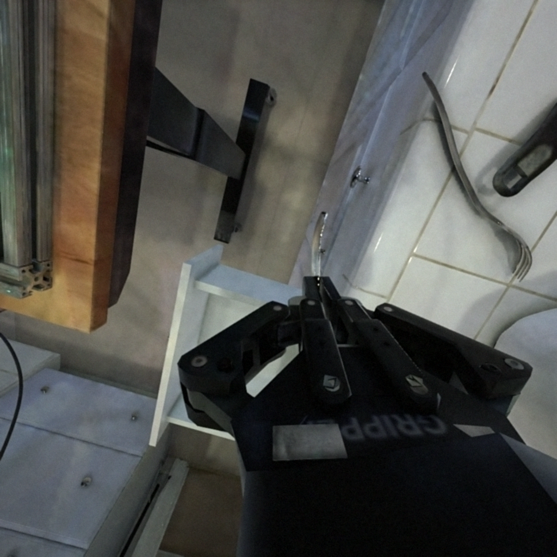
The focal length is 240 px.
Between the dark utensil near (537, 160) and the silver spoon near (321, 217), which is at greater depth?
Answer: The dark utensil
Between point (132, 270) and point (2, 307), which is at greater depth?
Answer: Point (132, 270)
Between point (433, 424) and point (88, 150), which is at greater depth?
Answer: Point (88, 150)
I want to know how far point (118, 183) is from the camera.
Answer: 0.283 metres
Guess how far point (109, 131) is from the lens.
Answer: 0.248 metres
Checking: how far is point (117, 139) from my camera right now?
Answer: 0.261 metres
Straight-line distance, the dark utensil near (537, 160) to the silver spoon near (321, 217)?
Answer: 0.180 metres
